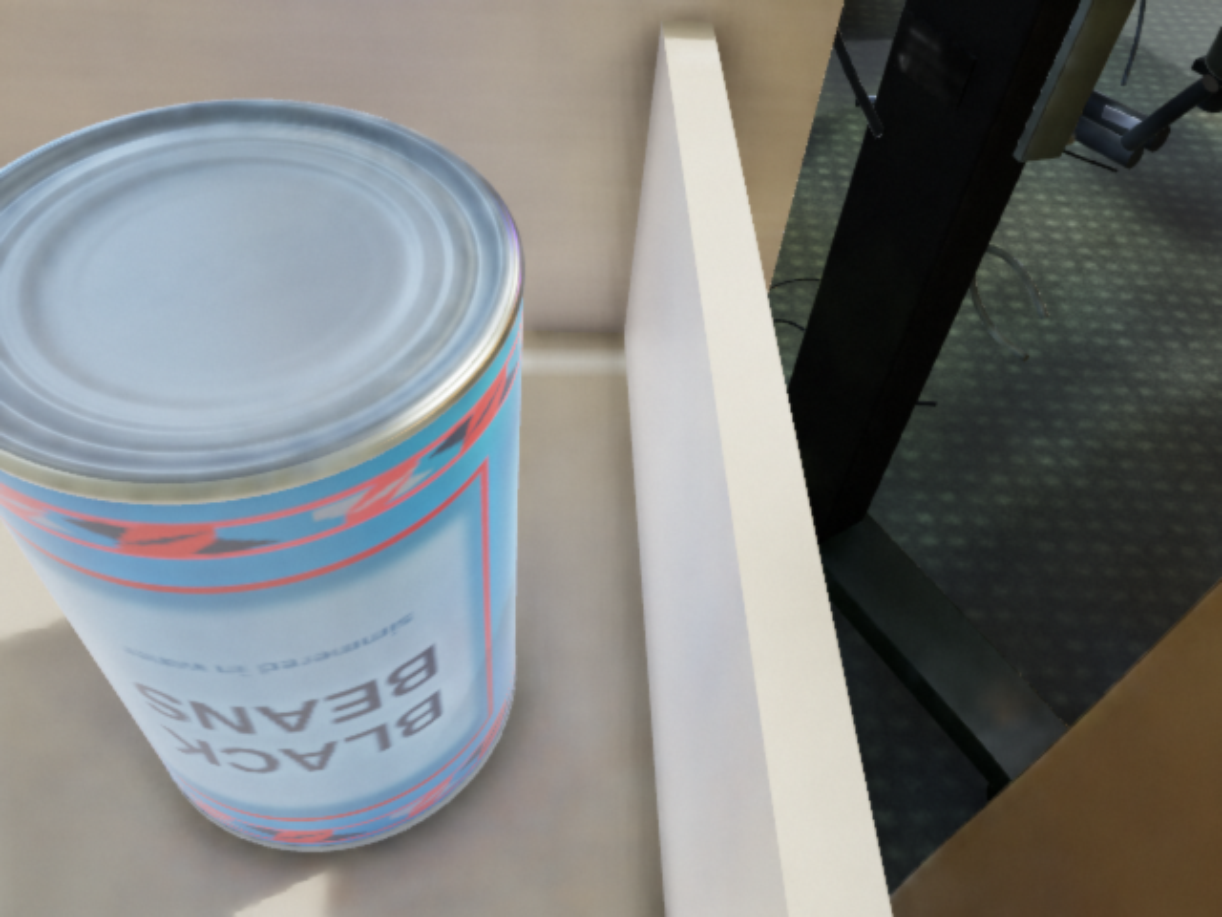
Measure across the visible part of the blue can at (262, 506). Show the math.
True size ~ 12.7 cm
Endpoints: (262, 99), (262, 843)
Apparent size = 843 - 99 = 744 px
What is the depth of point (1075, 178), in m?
1.308
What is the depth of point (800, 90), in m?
0.233
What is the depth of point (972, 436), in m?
1.017
